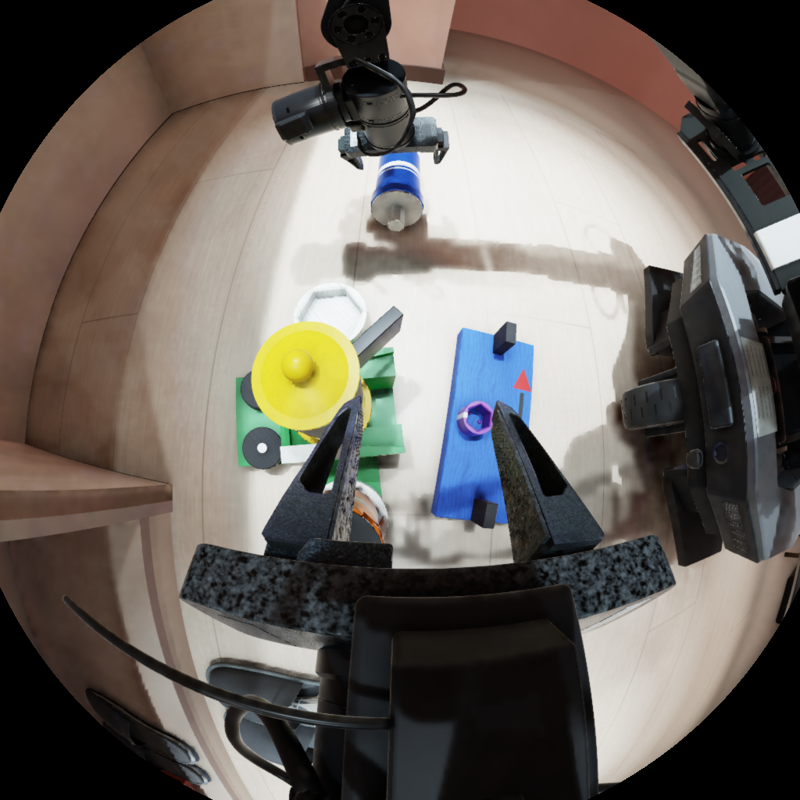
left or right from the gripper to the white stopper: Left.
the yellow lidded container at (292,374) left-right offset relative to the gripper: Left by 7 centimeters.
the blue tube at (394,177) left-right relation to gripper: Left.
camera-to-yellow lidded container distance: 17 centimeters.
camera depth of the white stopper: 40 centimeters.
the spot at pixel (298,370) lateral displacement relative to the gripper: Left by 7 centimeters.
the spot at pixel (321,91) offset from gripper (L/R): Left by 9 centimeters.
